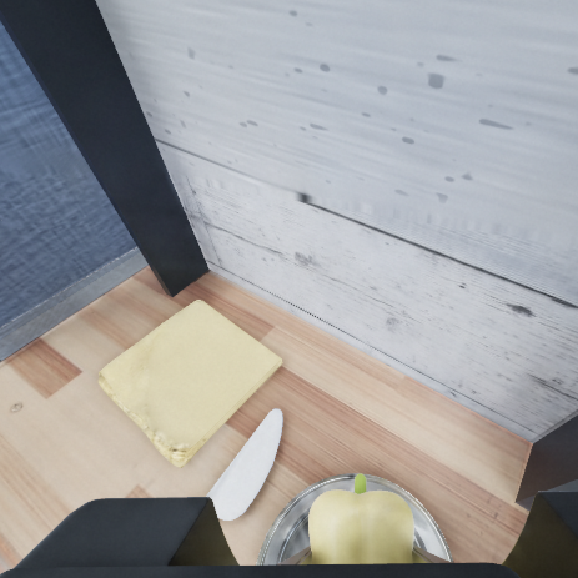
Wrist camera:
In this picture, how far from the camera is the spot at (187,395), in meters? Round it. 0.24 meters
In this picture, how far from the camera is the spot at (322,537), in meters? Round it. 0.10 meters
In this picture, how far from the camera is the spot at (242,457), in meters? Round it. 0.20 meters
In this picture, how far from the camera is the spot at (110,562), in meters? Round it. 0.04 meters
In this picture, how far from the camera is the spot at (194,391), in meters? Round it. 0.24 meters
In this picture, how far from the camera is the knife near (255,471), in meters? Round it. 0.19 meters
